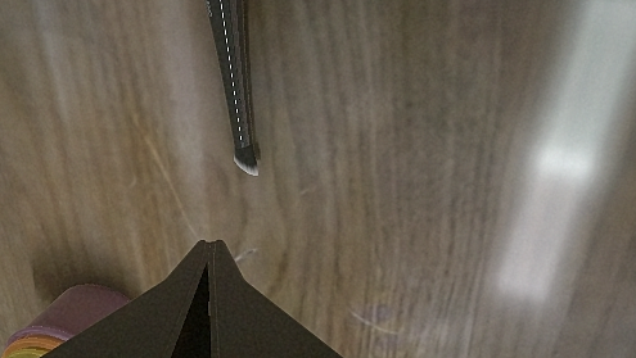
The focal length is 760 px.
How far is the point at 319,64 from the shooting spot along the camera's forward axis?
253 millimetres

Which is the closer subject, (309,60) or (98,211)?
(309,60)

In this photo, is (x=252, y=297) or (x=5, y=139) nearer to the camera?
(x=252, y=297)

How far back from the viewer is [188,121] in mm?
278

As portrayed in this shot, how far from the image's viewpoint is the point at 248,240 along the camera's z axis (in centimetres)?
29.9

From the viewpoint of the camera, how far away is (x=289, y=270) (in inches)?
11.86

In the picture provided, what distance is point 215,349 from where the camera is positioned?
109 millimetres

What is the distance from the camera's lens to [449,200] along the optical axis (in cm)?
26.5

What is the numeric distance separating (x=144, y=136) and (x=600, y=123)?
159 mm

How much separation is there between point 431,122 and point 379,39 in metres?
0.03

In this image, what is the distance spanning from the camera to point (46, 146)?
0.30m

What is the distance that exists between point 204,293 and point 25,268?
0.758ft

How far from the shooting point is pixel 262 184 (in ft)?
0.93

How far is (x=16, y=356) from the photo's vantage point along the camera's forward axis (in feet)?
0.98

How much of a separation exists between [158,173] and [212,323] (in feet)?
0.60

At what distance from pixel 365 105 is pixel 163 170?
0.09 m

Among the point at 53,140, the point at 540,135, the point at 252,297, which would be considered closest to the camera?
the point at 252,297

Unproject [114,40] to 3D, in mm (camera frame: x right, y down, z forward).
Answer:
(-73, -50, 269)

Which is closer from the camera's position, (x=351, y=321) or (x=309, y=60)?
(x=309, y=60)

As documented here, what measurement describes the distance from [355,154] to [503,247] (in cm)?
6.1

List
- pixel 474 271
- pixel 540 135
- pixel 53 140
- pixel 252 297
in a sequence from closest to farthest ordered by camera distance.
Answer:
pixel 252 297, pixel 540 135, pixel 474 271, pixel 53 140

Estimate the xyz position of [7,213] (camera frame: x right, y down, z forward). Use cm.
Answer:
(-14.1, 1.5, 33.1)

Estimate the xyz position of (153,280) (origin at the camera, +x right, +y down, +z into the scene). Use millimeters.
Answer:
(-72, 45, 326)
